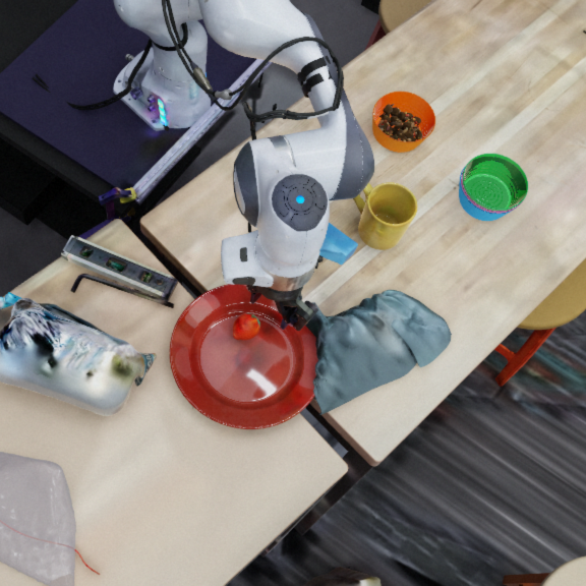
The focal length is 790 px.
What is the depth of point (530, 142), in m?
1.550
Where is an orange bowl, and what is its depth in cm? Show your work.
Position in the image: (422, 110)
Opposite edges: (372, 122), (435, 122)
Size in pixels = 435 − 372 = 63 px
Physical size ≈ 12.3 cm
Distance = focal length × physical size ÷ size in pixels = 790 × 12.3 ÷ 63 = 154.2 cm
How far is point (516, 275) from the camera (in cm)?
142.7
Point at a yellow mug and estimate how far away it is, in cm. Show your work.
Position in the image: (376, 225)
Opposite edges: (382, 183), (392, 247)
Size in pixels = √((392 − 382)² + (247 − 183)²) = 65 px
Physical size ≈ 11.9 cm
Distance = focal length × physical size ÷ size in pixels = 790 × 11.9 ÷ 65 = 144.6 cm
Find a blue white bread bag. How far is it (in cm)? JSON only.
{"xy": [42, 358], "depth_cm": 120.6}
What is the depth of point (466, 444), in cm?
227.3
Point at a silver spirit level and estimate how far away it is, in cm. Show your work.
Position in the image: (81, 247)
Opposite edges: (65, 245), (173, 291)
Size in pixels = √((173 − 65)² + (291 − 245)²) = 117 px
Physical size ≈ 20.7 cm
Distance = focal length × physical size ÷ size in pixels = 790 × 20.7 ÷ 117 = 139.8 cm
